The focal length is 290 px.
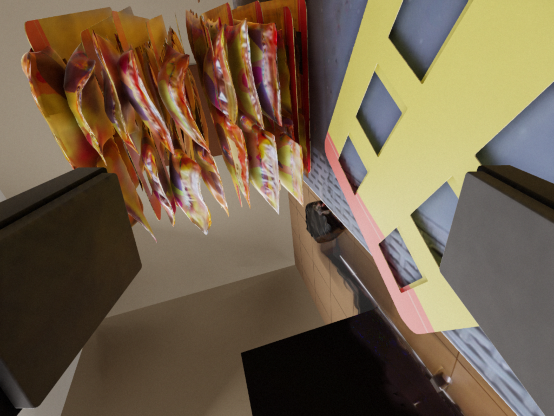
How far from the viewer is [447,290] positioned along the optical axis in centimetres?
14.8

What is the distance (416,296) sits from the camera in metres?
0.17

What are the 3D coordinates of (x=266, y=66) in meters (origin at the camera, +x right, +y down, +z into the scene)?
(-0.008, -0.106, 0.218)

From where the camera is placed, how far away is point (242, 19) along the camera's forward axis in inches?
11.04

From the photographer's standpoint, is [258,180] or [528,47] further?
[258,180]

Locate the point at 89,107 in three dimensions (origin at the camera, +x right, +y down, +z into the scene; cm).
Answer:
(-12.8, -6.9, 19.8)

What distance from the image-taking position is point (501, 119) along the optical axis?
0.330 ft

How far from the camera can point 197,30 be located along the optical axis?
24.8 centimetres

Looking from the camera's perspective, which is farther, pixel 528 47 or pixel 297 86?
pixel 297 86

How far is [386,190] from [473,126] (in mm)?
72

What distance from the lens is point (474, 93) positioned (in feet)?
0.35

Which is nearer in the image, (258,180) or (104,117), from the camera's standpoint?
(104,117)

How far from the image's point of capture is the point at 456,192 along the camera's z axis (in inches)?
5.11

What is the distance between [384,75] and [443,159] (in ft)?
0.20

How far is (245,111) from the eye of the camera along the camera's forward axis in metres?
0.25

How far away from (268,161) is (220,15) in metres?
0.15

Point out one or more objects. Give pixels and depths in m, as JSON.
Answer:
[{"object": "pale yellow card", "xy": [434, 134], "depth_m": 0.131}, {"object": "packed card", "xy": [180, 104], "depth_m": 0.213}]

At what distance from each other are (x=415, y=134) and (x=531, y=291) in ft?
0.37
